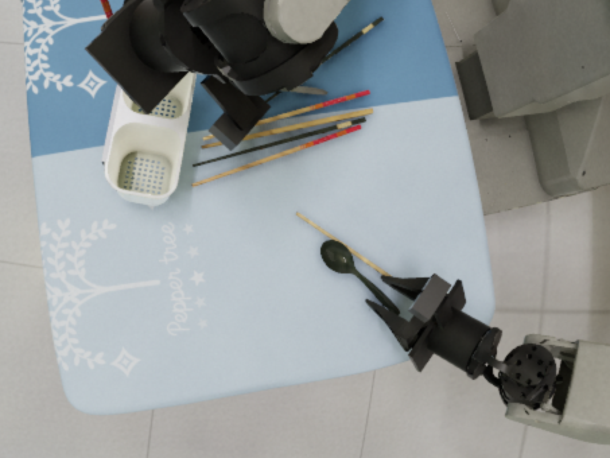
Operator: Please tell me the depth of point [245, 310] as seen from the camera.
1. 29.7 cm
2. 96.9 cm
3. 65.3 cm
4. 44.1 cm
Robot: 3
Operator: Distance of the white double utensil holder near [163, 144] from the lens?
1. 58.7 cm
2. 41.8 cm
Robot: 1
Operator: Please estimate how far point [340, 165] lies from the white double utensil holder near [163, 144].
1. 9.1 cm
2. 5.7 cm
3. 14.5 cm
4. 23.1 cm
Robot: 4
